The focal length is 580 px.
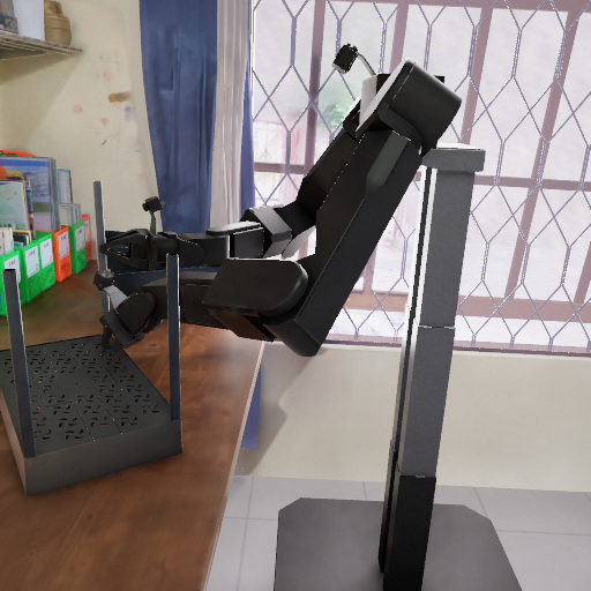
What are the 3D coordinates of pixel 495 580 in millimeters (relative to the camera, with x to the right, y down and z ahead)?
(498, 707, 1450)

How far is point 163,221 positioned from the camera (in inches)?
73.57

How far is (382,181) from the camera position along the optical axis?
81.1 cm

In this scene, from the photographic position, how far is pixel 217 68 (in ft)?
5.457

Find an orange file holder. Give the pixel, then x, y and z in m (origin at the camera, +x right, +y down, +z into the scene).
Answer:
[65,249], at (-0.676, -0.134, 1.714)

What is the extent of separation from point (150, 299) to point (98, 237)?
253 mm

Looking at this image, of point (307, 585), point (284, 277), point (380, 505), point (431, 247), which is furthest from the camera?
point (380, 505)

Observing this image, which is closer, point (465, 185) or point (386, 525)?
point (465, 185)

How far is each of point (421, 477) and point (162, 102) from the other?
4.069 ft

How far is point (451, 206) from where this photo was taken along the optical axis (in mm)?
1080

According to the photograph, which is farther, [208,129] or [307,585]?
[208,129]

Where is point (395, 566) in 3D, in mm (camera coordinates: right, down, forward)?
(228, 618, 1334)

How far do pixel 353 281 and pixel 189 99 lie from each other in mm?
1127

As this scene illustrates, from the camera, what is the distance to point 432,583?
1.431 meters

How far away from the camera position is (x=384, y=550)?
1435mm

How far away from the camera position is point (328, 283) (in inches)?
29.84

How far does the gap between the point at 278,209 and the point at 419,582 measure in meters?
0.933

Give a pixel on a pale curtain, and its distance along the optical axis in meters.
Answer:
(229,174), 1.804 meters

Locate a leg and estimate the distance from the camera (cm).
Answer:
(24, 397), 74.4 cm

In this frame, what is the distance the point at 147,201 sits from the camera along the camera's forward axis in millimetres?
1145
